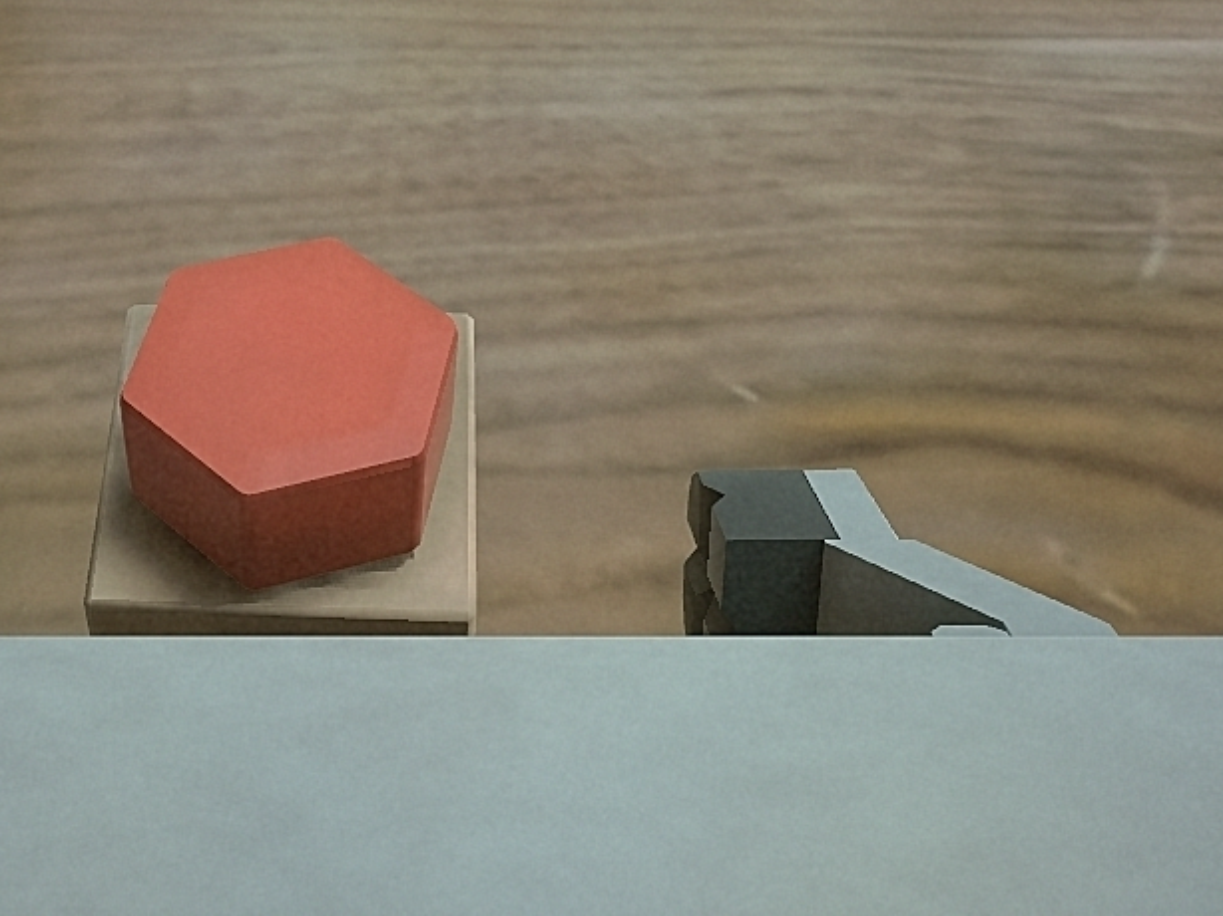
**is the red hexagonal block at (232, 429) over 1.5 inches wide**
no

